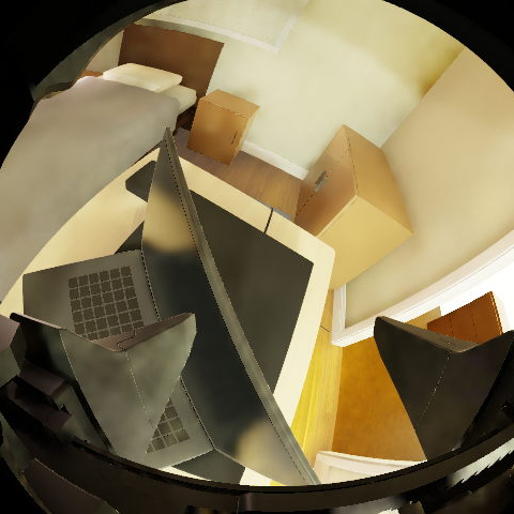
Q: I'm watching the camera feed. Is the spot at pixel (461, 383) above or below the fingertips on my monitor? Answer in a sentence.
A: In the photo, the spot at pixel (461, 383) is below the fingertips.
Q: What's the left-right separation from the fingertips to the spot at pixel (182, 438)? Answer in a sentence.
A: For the fingers to line up with the spot at pixel (182, 438), the hand should shift 0.132 metres left.
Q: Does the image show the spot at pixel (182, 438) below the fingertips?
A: Yes.
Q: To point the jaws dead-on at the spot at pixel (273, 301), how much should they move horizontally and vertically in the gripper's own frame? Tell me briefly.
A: You'd move 0.008 metres left and 0.113 metres down.
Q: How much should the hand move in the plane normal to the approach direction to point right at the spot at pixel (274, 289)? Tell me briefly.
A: Shift 0.006 metres left and 0.095 metres down.
